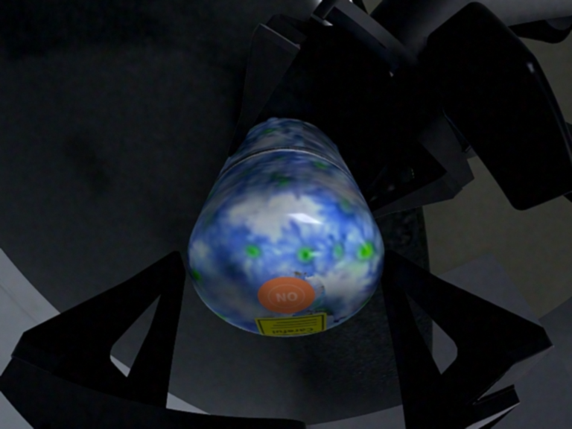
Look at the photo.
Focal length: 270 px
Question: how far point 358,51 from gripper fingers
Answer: roughly 4.9 in

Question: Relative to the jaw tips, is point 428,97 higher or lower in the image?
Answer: In the image, point 428,97 appears higher than the jaw tips.

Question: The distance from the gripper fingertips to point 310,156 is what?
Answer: I estimate 1.9 in.

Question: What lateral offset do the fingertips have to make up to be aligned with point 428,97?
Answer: Looks like 2.5 in to the right.

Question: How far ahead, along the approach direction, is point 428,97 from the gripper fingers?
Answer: Close to 1.0 in.

